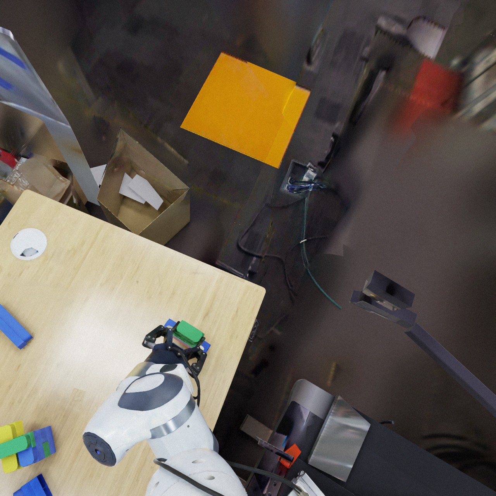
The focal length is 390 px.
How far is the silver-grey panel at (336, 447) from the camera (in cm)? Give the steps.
Physical span ~ 16.3 cm
Edges: (325, 472), (354, 409)
Span in pixels = sqrt((354 - 325)**2 + (472 - 409)**2) = 69 px
Distance from the camera = focal length * physical span / span in pixels = 390 * 16.3 / 69 = 92.1 cm
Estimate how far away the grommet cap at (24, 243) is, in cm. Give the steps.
Physical span ~ 8.9 cm
Edges: (11, 243), (45, 243)
Span in pixels = 45 - 11 = 34 px
Distance from the camera = focal length * physical span / span in pixels = 390 * 8.9 / 34 = 102.1 cm
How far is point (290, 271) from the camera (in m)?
2.001
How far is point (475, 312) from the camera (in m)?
2.070
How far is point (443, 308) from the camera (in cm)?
205.2
